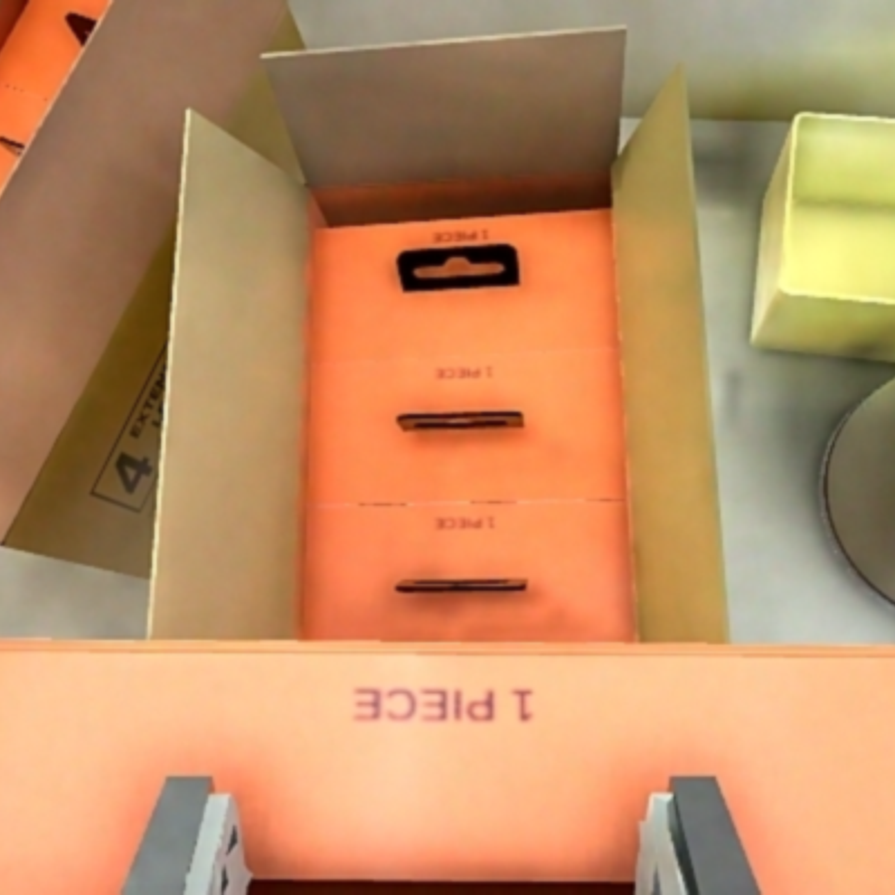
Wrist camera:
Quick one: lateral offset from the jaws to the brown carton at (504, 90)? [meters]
0.019 meters right.
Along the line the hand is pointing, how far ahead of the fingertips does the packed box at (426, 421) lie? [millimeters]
211 millimeters.
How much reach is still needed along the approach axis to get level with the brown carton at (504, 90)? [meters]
0.252 meters.
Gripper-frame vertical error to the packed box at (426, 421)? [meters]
0.072 meters down.
